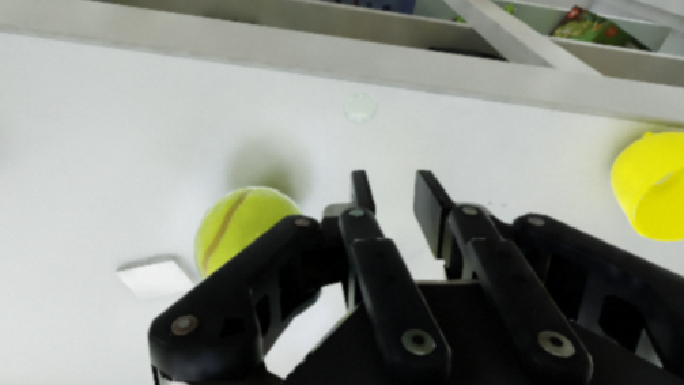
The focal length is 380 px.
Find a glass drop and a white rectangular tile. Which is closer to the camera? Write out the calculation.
Glass drop: at (365, 104), depth ≈ 19.5 cm
White rectangular tile: at (158, 278), depth ≈ 28.0 cm
Depths: 19.5 < 28.0
Answer: glass drop
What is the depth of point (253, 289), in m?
0.09
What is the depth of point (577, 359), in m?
0.07
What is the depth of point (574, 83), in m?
0.23
